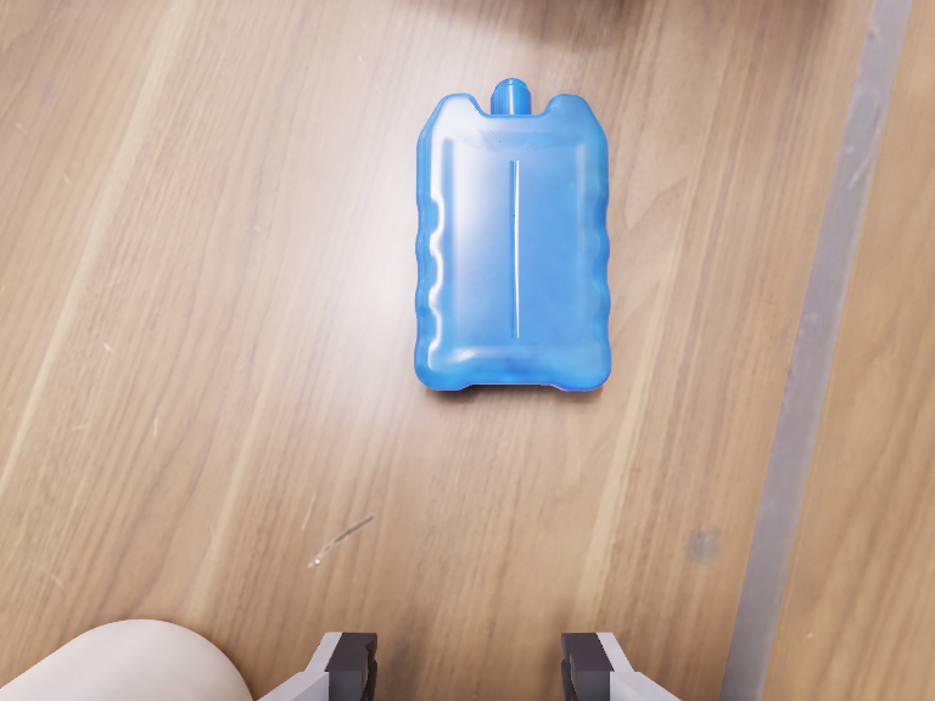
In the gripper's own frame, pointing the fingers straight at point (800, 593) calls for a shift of 15.8 centimeters right and 2.2 centimeters down.
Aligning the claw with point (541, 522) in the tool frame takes 3.5 centimeters right and 1.1 centimeters up.
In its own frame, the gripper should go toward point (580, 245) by 4.8 centimeters right and 13.9 centimeters up.
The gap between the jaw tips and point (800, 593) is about 17.4 centimeters.
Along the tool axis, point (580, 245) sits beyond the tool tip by 4.4 centimeters.
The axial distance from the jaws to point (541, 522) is 6.8 centimeters.
